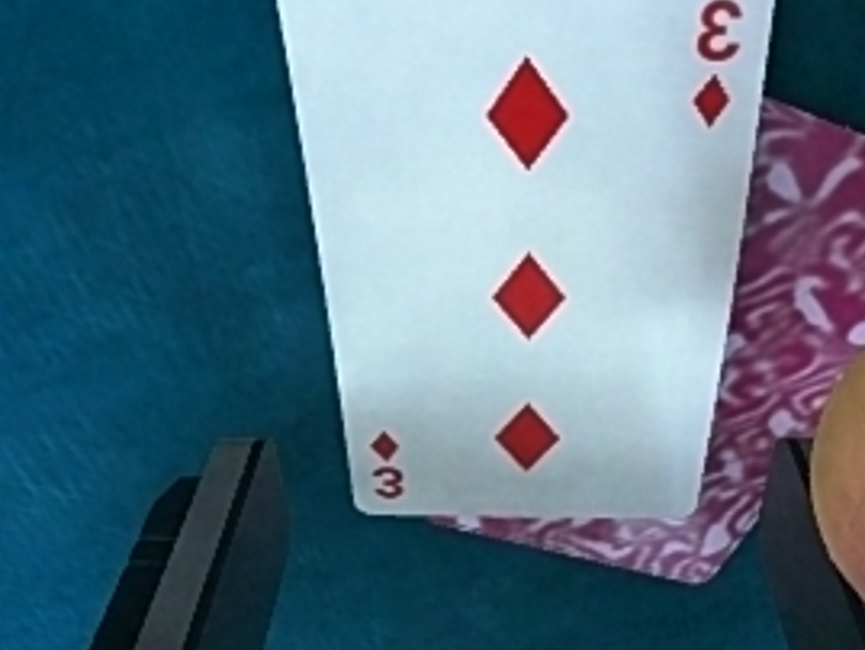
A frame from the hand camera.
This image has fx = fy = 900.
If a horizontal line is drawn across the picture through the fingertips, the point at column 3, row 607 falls below it.
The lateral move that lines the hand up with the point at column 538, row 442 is 0.1 inches to the right.
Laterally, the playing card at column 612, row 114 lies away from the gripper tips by 0.4 inches to the right.
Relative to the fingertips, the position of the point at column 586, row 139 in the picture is higher.
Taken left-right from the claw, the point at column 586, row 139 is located 0.3 inches to the right.
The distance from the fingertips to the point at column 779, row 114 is 2.4 inches.
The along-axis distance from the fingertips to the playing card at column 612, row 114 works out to 0.5 inches.
